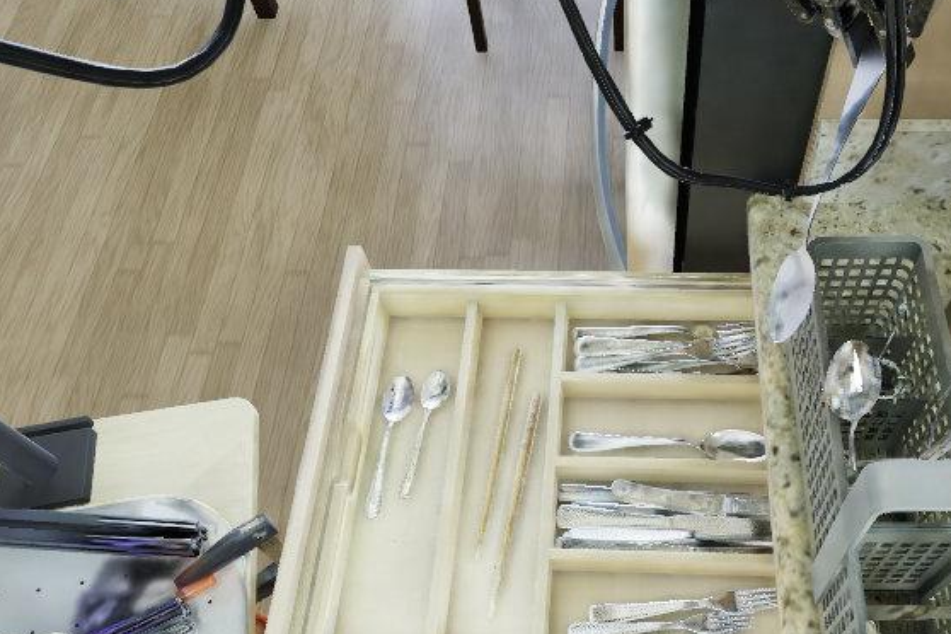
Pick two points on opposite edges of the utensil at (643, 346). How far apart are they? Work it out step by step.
Physical span ≈ 12.1 cm
Opposite edges: (574, 346), (686, 346)
Span in pixels = 686 − 574 = 112 px
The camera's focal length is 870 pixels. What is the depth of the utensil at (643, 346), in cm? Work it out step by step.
Depth = focal length × physical span ÷ span in pixels = 870 × 12.1 ÷ 112 = 94.0 cm
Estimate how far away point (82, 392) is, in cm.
188.0
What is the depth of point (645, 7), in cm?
73.5
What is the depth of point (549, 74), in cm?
229.4
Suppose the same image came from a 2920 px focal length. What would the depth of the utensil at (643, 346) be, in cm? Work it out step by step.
Depth = focal length × physical span ÷ span in pixels = 2920 × 12.1 ÷ 112 = 315.5 cm
